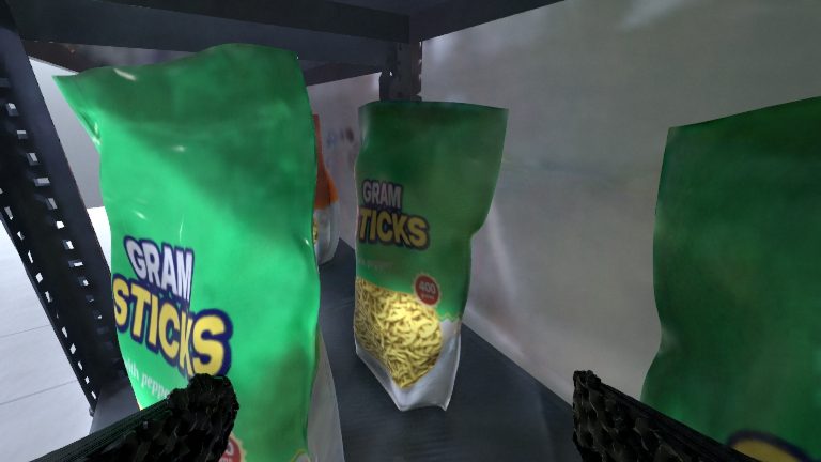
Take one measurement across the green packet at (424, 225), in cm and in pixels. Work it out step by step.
True size ≈ 26.7 cm
Endpoints: (411, 409), (434, 101)
Size in the image = √((434 − 411)² + (409 − 101)²) = 309 px
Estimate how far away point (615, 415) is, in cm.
6.9
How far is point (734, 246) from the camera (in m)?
0.10
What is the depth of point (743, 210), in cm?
10.0
